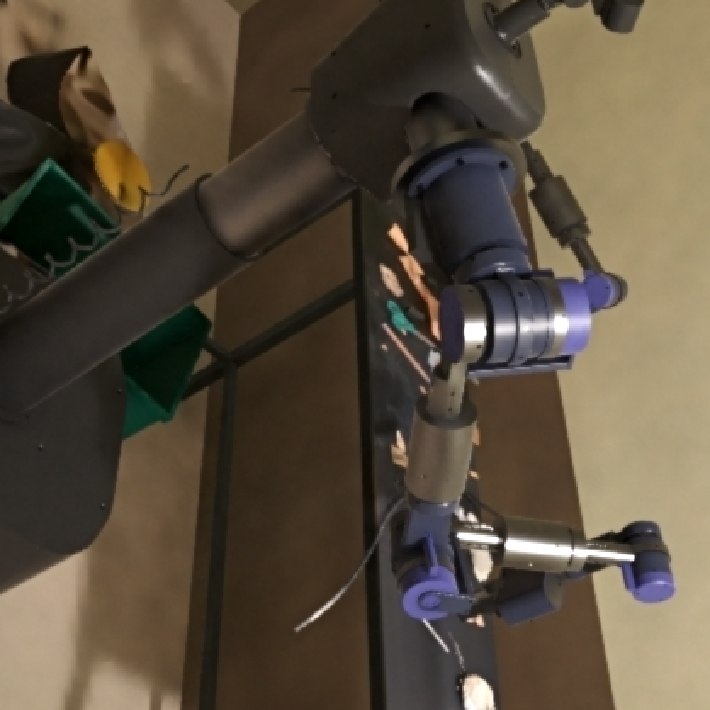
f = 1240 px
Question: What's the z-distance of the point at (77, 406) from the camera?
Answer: 7.7 feet.

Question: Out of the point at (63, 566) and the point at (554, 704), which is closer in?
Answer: The point at (554, 704).

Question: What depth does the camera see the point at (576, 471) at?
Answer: 7.9 feet.

